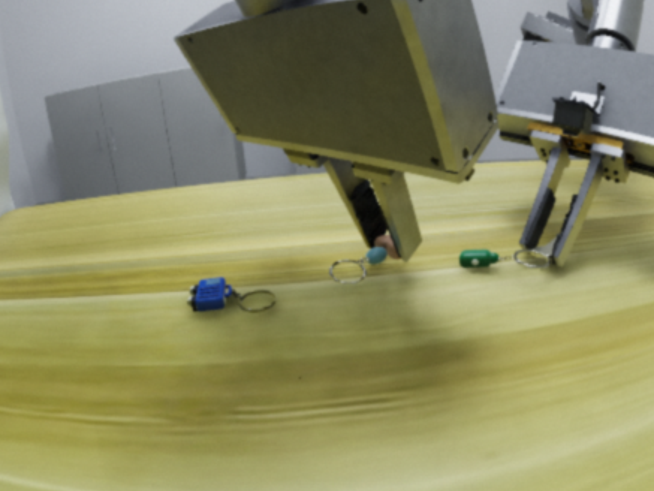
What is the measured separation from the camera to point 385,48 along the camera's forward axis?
0.14 metres

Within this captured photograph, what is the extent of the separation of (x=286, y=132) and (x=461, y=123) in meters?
0.10

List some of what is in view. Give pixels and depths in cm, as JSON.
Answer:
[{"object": "blue charm", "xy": [214, 292], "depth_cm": 27.0}]

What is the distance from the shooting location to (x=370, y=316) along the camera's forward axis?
0.840ft

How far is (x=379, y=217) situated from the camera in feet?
0.97

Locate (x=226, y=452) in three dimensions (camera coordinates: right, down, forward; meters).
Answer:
(-0.041, 0.089, 0.169)

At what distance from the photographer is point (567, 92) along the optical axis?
291 millimetres

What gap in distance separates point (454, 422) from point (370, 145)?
13.0cm

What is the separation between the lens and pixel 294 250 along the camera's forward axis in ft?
1.11

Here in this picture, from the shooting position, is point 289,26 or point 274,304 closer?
point 289,26

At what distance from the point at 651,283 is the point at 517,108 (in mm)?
172

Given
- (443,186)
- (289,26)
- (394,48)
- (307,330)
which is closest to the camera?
(394,48)

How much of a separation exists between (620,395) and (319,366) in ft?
0.52

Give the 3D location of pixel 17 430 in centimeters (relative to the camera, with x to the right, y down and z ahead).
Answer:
(-15.5, 9.6, 16.8)

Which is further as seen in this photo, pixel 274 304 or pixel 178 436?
pixel 274 304

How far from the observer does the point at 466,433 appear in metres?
0.17

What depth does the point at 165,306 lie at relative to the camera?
10.80 inches

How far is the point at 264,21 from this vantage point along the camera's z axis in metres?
0.17
